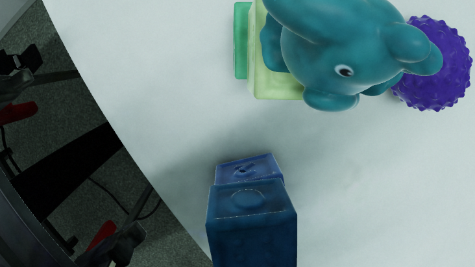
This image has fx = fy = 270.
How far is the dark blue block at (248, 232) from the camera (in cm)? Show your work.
Actual size ≈ 5.3 cm
Endpoints: (207, 237), (297, 227)
Size in the image = sqrt((297 - 207)^2 + (237 - 227)^2) = 91 px
Distance = focal length * actual size / size in the image = 270 * 5.3 / 91 = 15.7 cm
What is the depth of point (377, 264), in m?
0.311
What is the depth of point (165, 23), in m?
0.209
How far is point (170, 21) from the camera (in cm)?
20.8
